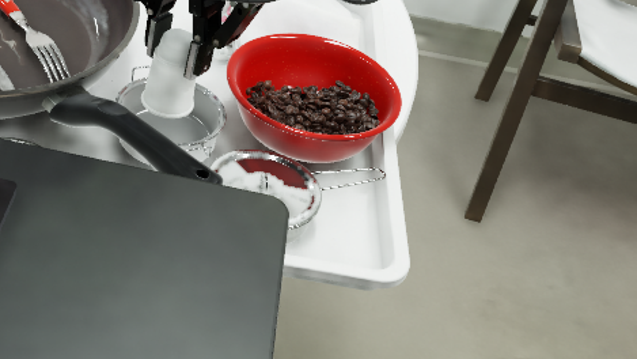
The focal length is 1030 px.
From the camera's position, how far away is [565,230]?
2155 millimetres

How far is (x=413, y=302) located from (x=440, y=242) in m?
0.183

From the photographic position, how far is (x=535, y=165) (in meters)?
2.302

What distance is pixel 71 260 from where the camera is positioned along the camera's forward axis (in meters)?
0.523

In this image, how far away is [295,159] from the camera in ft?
3.107

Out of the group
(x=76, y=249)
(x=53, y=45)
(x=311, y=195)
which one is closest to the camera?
(x=76, y=249)

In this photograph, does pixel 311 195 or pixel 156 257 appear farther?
pixel 311 195

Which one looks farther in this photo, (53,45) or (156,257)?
(53,45)

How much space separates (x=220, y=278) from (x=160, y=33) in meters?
0.363

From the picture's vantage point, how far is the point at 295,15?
103.8cm

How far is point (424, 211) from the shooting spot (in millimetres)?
2099

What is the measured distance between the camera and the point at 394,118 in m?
0.933

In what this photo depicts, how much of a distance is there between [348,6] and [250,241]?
641mm

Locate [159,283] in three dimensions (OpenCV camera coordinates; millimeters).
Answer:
(-81, 53, 525)

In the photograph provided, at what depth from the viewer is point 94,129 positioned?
3.000ft

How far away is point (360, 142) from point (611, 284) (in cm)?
127.3

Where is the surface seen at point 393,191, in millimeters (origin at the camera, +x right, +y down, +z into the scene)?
(63, 10, 903)
